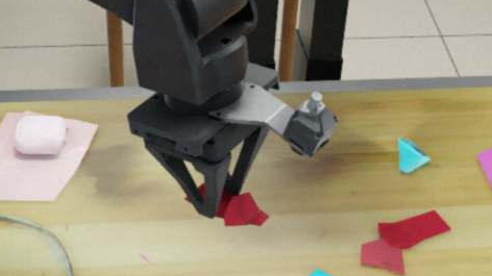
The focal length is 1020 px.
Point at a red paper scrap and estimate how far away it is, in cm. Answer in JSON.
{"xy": [379, 249], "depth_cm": 90.3}
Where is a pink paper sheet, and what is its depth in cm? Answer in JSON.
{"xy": [19, 171], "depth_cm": 96.2}
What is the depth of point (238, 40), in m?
0.688
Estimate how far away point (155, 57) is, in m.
0.681
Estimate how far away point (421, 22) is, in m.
2.554
